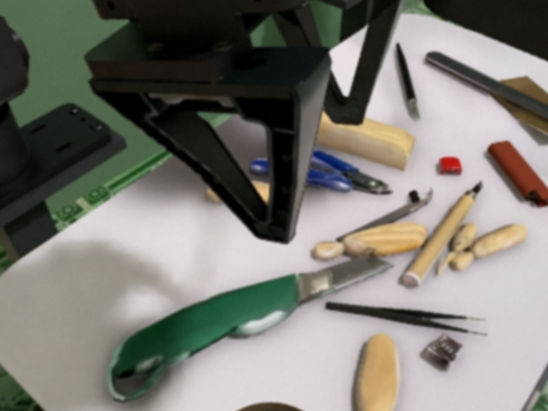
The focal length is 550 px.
how far away is the blue handled cutting pliers near (327, 182) from the camera in this shot
[A] 89cm [B] 12cm [C] 46cm [D] 24cm
Answer: C
Please tell me the depth of the black tweezers near (385, 312) as seen from the camera.
[A] 22cm [B] 37cm [C] 64cm [D] 110cm
Answer: B
Who's farther from the camera here, the leaf shaped wooden carving near (377, 379) or the spot at (239, 111)?
[A] the leaf shaped wooden carving near (377, 379) [B] the spot at (239, 111)
Answer: A
